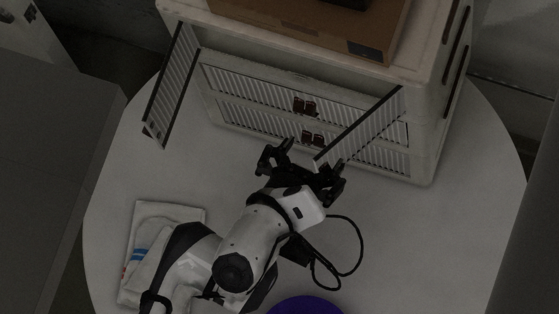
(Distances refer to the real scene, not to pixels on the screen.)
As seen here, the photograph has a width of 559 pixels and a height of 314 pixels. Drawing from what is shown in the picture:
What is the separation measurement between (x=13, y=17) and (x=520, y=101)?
1170 millimetres

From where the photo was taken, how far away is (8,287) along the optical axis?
1748 mm

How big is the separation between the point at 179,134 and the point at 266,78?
583 mm

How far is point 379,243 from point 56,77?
2.109 metres

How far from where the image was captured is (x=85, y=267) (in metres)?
3.880

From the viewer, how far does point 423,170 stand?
3.716 meters

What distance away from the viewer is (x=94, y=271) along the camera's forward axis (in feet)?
12.721

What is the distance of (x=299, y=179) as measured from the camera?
121.38 inches

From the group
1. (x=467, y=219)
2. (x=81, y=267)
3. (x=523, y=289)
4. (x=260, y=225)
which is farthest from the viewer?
(x=81, y=267)

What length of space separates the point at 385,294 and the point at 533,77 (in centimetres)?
55.6

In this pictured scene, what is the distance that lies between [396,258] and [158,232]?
482 millimetres

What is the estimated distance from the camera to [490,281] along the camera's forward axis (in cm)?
380.8

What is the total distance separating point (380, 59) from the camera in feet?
9.971

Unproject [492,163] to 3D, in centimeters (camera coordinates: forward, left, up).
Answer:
(386.0, -43.1, -1.4)

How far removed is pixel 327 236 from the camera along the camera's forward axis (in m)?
3.854

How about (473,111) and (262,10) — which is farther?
(473,111)

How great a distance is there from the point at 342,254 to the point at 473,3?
591 mm

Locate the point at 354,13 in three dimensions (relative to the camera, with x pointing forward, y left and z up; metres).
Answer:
(3.000, -0.117, 0.226)

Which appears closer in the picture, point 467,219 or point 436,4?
point 436,4

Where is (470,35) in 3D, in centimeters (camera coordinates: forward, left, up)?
(372.2, -37.1, 23.6)

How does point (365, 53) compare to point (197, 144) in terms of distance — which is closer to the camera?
point (365, 53)

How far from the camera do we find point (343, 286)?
12.564 ft

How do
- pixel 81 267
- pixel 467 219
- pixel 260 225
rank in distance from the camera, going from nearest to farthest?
pixel 260 225, pixel 467 219, pixel 81 267
